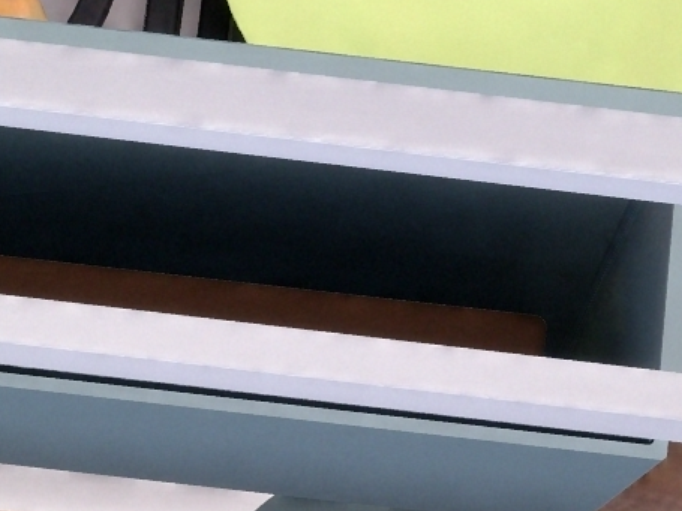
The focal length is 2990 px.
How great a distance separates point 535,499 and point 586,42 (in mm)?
137

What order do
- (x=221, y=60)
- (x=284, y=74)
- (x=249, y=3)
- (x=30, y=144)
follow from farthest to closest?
1. (x=249, y=3)
2. (x=30, y=144)
3. (x=221, y=60)
4. (x=284, y=74)

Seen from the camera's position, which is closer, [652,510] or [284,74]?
[284,74]

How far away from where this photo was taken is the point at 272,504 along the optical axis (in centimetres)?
50.3

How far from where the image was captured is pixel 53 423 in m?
0.459

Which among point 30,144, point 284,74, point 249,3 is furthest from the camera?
point 249,3

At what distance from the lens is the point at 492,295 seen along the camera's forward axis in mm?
513

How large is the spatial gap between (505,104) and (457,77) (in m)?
0.191

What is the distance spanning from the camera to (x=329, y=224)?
1.615 feet

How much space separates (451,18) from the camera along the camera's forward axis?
1.926ft

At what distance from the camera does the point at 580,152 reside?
0.838ft

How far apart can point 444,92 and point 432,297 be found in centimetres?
26.1

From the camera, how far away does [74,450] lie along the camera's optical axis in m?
0.481

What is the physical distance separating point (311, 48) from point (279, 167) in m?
0.108

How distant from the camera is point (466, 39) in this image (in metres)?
0.587

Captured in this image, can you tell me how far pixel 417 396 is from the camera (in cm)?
37.3

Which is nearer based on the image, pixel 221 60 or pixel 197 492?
pixel 221 60

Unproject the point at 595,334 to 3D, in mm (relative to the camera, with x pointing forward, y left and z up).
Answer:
(502, -43, -13)

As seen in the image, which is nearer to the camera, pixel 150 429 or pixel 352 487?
pixel 150 429

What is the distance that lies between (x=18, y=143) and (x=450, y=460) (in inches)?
3.42

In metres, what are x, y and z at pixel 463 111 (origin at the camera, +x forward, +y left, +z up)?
(0.256, -0.011, 0.012)

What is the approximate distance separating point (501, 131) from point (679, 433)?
131mm

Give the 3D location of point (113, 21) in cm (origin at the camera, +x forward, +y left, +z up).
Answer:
(60.8, 4.6, 4.8)
